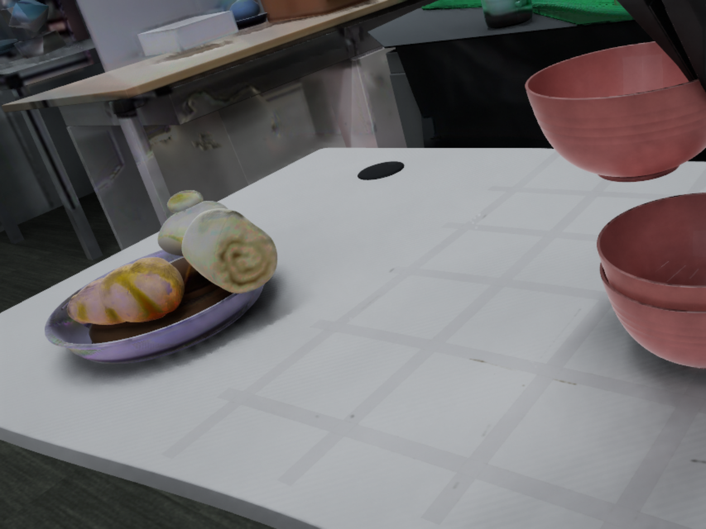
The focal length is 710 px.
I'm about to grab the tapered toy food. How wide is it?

Somewhere near 4.5 centimetres.

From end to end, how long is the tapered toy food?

I'd put the tapered toy food at 9.7 centimetres.

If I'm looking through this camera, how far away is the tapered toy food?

It's roughly 55.6 centimetres from the lens.

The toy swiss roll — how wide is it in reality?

Somewhere near 5.7 centimetres.

